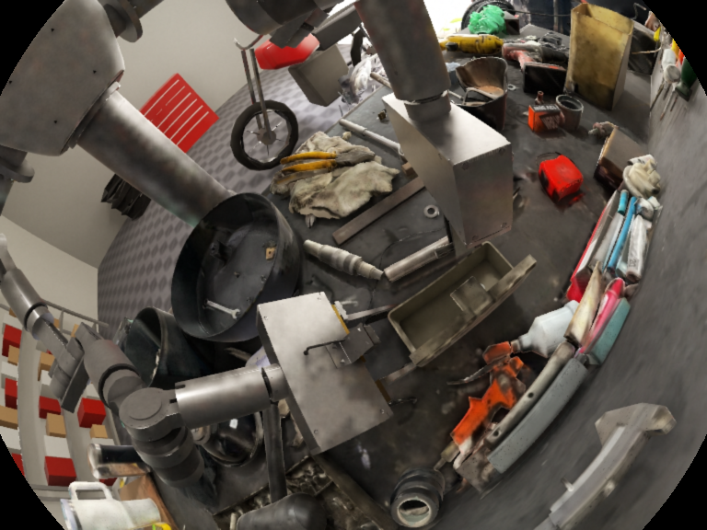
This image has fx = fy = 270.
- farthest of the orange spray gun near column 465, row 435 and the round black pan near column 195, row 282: the round black pan
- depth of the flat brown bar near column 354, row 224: 459 millimetres
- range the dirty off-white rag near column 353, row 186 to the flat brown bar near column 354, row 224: 72 millimetres
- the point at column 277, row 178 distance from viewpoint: 538 millimetres
